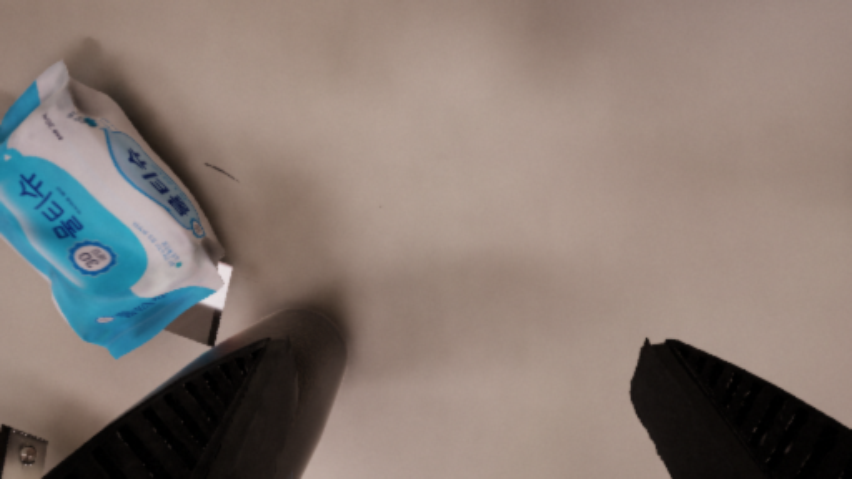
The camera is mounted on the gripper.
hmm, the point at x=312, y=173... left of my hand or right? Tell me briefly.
Left, judging by the image.
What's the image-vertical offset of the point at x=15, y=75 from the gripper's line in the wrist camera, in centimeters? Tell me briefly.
Looks like 5.5 cm up.
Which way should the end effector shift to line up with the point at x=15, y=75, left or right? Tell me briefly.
Left!
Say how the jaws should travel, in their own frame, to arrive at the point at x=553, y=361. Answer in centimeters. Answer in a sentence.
You'd move 6.5 cm right, 9.7 cm down and 10.1 cm forward.
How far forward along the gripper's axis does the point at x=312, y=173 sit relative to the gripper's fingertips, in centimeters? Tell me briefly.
Approximately 14.7 cm.
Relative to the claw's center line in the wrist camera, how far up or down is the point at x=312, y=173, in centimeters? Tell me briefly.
A correction of 0.5 cm up.
